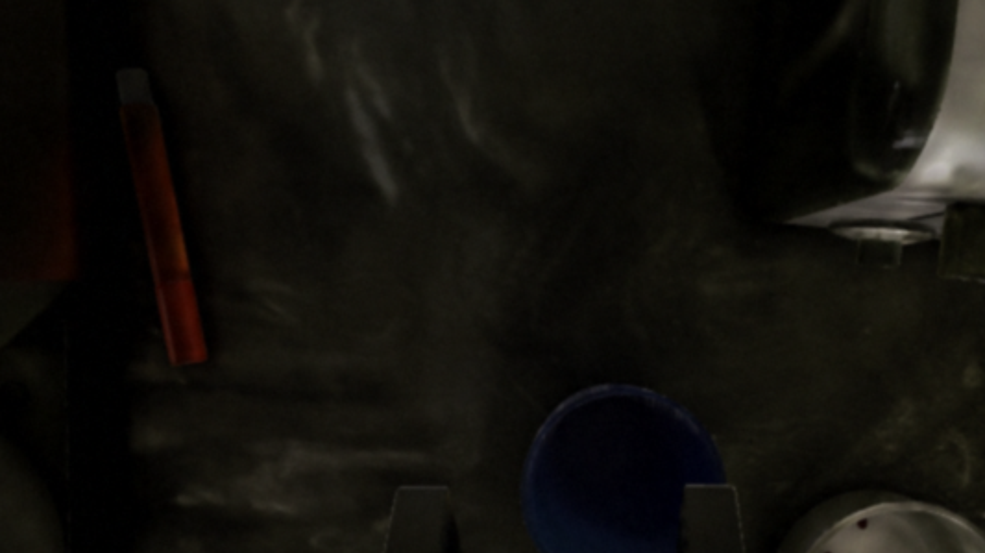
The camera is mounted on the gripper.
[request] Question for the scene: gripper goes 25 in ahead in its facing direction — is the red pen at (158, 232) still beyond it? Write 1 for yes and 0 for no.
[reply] 0
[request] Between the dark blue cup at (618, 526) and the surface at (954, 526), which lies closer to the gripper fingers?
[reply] the dark blue cup
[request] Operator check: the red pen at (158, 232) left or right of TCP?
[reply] left
